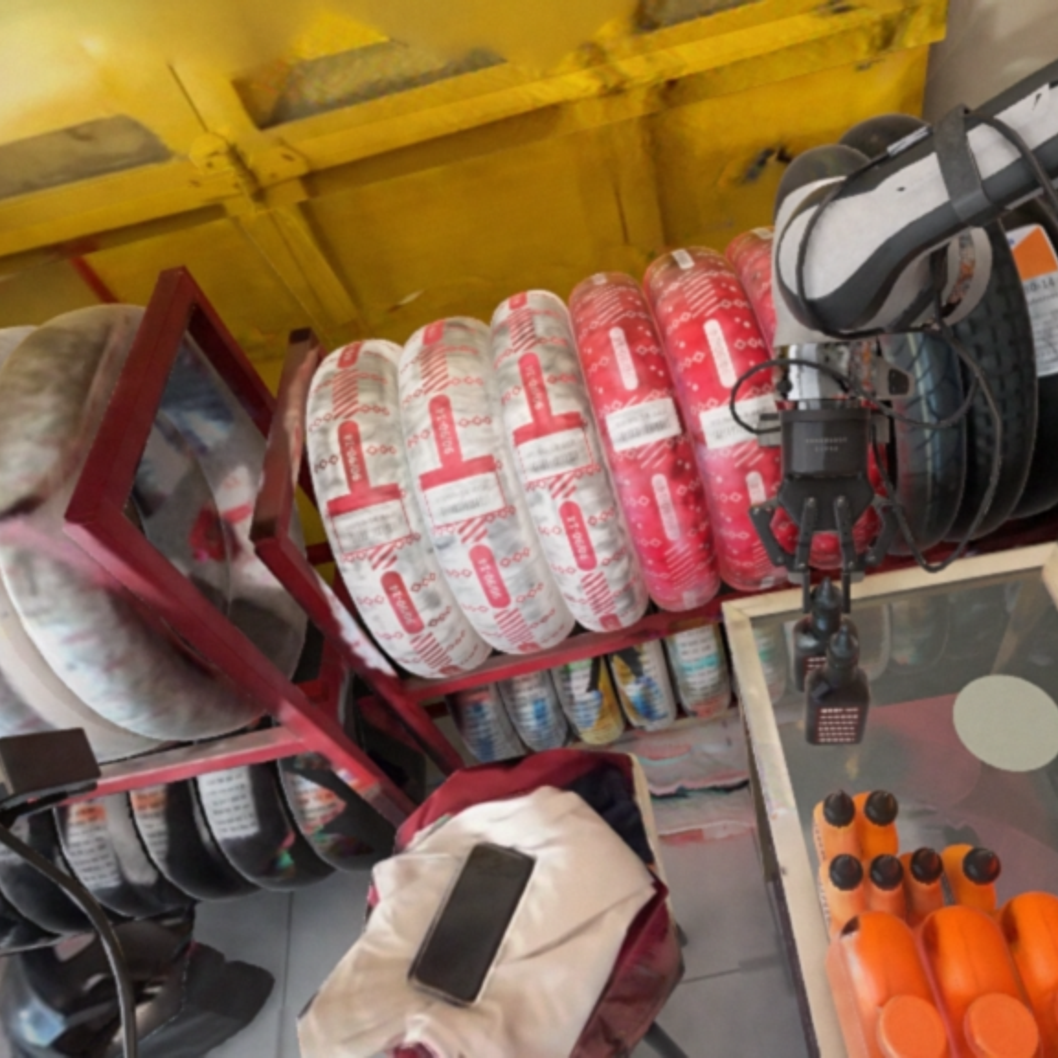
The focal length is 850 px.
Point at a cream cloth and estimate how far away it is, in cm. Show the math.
Location: (562, 926)
Opposite edges: (371, 885), (593, 1018)
Size in pixels = √((593 - 371)² + (1018 - 885)²) = 259 px
Real size ≈ 29.1 cm
Depth = focal length × real size / size in pixels = 850 × 29.1 / 259 = 95.5 cm
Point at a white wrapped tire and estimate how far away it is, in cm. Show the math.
Location: (463, 405)
Opposite edges: (427, 325), (524, 653)
Size in pixels = √((524 - 427)² + (653 - 325)²) = 342 px
Real size ≈ 46.3 cm
Depth = focal length × real size / size in pixels = 850 × 46.3 / 342 = 115.1 cm
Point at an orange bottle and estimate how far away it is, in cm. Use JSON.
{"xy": [838, 829], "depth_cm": 69.1}
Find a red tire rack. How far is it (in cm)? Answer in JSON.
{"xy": [287, 452], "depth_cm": 109.4}
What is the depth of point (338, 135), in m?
1.25
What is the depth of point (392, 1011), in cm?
88.5
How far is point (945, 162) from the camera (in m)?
0.52
